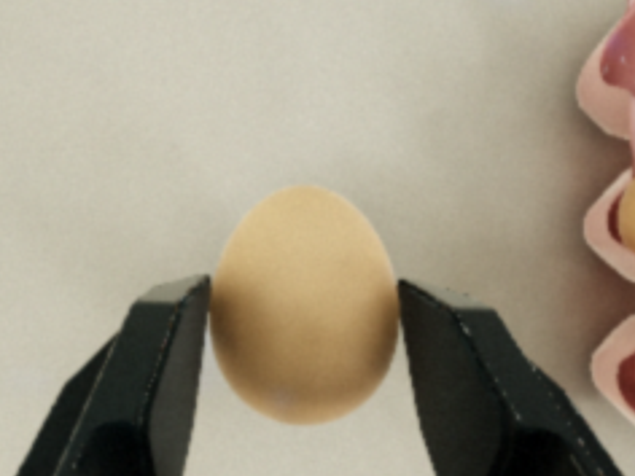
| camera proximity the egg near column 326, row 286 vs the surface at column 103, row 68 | the egg near column 326, row 286 |
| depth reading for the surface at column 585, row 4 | 19.3 cm |
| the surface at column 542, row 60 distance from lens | 18.6 cm |
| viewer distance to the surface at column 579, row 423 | 6.9 cm |
